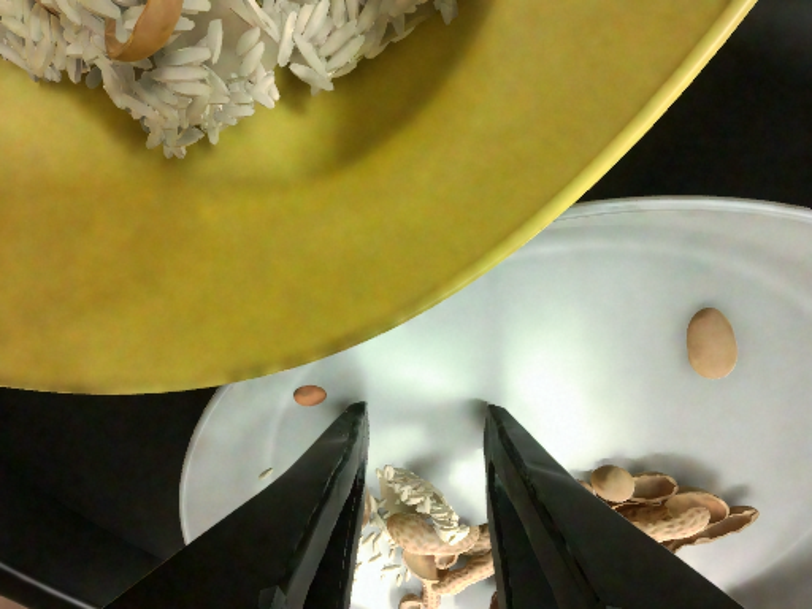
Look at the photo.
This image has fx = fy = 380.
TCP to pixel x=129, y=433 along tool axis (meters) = 0.005
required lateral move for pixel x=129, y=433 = left
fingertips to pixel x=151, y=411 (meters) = 0.075
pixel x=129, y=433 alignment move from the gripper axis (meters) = left 0.084, down 0.011
